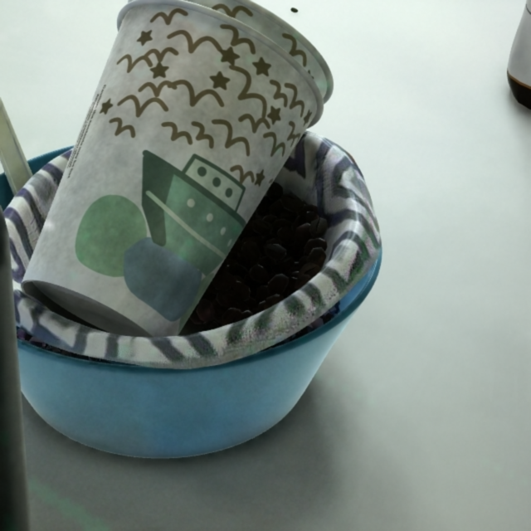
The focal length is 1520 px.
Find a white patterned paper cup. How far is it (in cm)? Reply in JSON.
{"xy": [170, 152], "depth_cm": 54.5}
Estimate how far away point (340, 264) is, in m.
0.550
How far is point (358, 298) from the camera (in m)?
0.581
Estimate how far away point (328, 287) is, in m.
0.545
